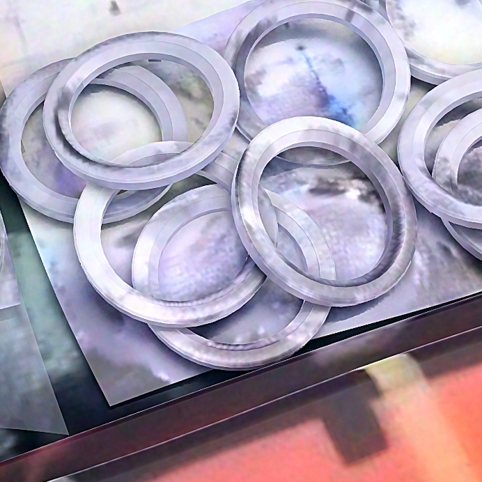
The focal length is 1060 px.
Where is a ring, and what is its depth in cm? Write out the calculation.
Pixel: (116, 175)
Edges: (43, 110), (238, 110)
Size in pixels = 238 - 43 = 195 px
Real size ≈ 8.5 cm
Distance from the camera = focal length × real size / size in pixels = 1060 × 8.5 / 195 = 46.2 cm
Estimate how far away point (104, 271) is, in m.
0.434
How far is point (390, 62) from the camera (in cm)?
47.9
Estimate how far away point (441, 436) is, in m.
0.394
